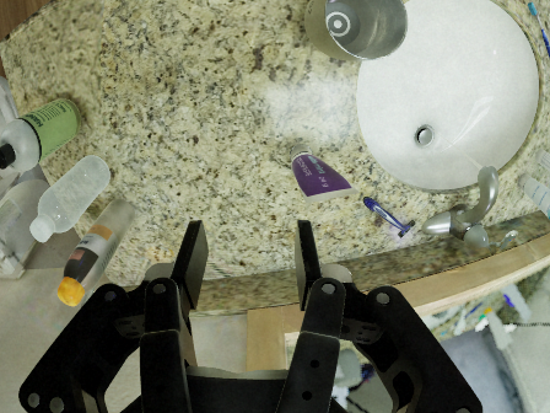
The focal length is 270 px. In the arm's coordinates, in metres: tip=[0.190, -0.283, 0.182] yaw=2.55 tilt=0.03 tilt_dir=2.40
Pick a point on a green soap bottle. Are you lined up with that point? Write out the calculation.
Green soap bottle: pixel (22, 139)
Going straight down, the gripper lands at: (256, 112)
Error right in the image ≈ -0.265 m
Error up in the image ≈ 0.032 m (as if seen from straight overhead; perspective puts the point's pixel below the landing spot)
Image right, in the arm's axes = (cos(yaw), sin(yaw)) = (cos(2.55), sin(2.55)) = (-0.830, 0.558)
Image up, in the arm's axes = (-sin(yaw), cos(yaw)) = (-0.558, -0.830)
Move = error right × image right + error up × image up = -0.265 × (-0.830, 0.558) + 0.032 × (-0.558, -0.830) = (0.202, -0.174) m
New position = tip + move = (0.190, -0.283) + (0.202, -0.174) = (0.392, -0.457) m
Length of the move = √(0.202² + (-0.174)²) = 0.267 m
Lined up (within 0.02 m)? 0.267 ≥ 0.02, so no
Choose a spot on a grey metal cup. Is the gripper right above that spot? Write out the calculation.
Grey metal cup: pixel (332, 20)
Going straight down, the gripper lands at: (256, 112)
Error right in the image ≈ 0.090 m
Error up in the image ≈ 0.123 m
Image right, in the arm's axes = (cos(yaw), sin(yaw)) = (cos(2.55), sin(2.55)) = (-0.830, 0.558)
Image up, in the arm's axes = (-sin(yaw), cos(yaw)) = (-0.558, -0.830)
Move = error right × image right + error up × image up = 0.090 × (-0.830, 0.558) + 0.123 × (-0.558, -0.830) = (-0.143, -0.052) m
New position = tip + move = (0.190, -0.283) + (-0.143, -0.052) = (0.047, -0.335) m
Length of the move = √((-0.143)² + (-0.052)²) = 0.152 m
Lined up (within 0.02 m)? 0.152 ≥ 0.02, so no
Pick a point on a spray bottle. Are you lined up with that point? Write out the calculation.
Spray bottle: pixel (95, 251)
Going straight down, the gripper lands at: (256, 112)
Error right in the image ≈ -0.214 m
Error up in the image ≈ -0.130 m
Image right, in the arm's axes = (cos(yaw), sin(yaw)) = (cos(2.55), sin(2.55)) = (-0.830, 0.558)
Image up, in the arm's axes = (-sin(yaw), cos(yaw)) = (-0.558, -0.830)
Move = error right × image right + error up × image up = -0.214 × (-0.830, 0.558) + (-0.130) × (-0.558, -0.830) = (0.250, -0.012) m
New position = tip + move = (0.190, -0.283) + (0.250, -0.012) = (0.440, -0.295) m
Length of the move = √(0.250² + (-0.012)²) = 0.250 m
Lined up (within 0.02 m)? 0.250 ≥ 0.02, so no
